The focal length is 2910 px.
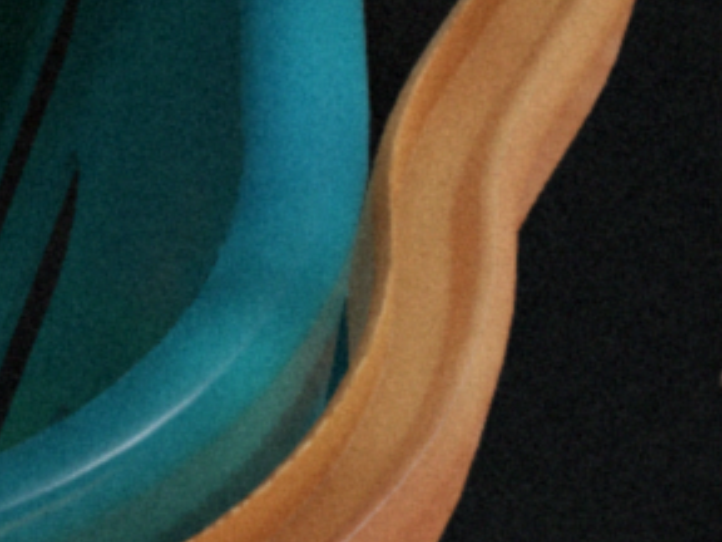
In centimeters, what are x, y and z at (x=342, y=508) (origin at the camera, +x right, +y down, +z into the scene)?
(-0.1, 1.4, 17.8)

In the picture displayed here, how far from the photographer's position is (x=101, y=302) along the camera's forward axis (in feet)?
0.756

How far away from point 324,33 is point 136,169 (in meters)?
0.037

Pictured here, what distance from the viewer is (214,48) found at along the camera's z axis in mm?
208

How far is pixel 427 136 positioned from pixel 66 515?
51mm

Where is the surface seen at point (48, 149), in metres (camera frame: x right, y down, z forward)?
(-0.029, -0.011, 0.272)

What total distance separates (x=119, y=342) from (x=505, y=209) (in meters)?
0.040

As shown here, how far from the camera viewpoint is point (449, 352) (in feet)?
0.608

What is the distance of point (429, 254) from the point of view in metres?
0.194

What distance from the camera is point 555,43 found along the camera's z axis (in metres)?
0.205

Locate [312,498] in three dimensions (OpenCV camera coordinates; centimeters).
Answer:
(-0.3, 1.4, 17.9)

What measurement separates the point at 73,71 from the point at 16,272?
2.1 cm

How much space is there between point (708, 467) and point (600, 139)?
58mm

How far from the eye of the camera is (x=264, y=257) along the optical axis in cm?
17.9

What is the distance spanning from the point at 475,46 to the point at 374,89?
0.185 m

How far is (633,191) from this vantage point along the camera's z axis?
39.1 centimetres

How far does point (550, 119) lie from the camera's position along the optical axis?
0.661 feet

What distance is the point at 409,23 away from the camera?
1.335 ft
